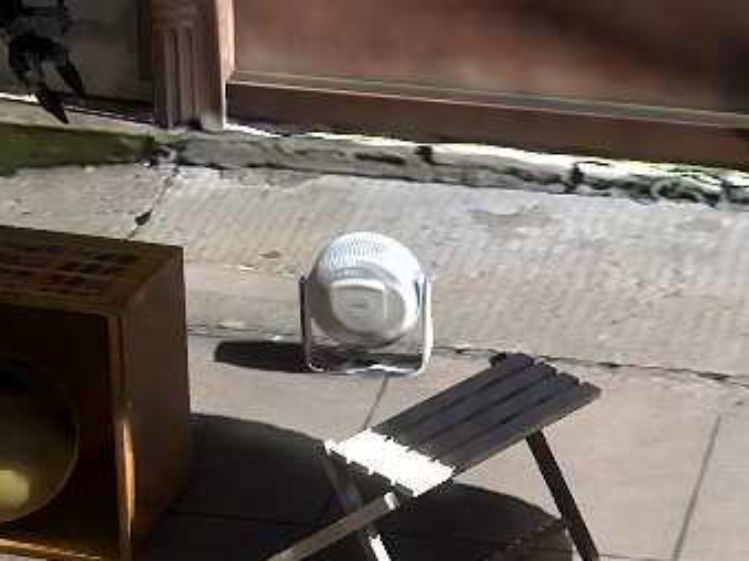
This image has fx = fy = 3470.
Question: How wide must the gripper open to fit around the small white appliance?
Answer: It's about 20 cm across.

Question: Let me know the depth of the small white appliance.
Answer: The depth is 507 cm.

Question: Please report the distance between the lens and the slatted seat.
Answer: Depth: 441 cm.

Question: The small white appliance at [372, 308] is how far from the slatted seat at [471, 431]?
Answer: Best guess: 71 cm.

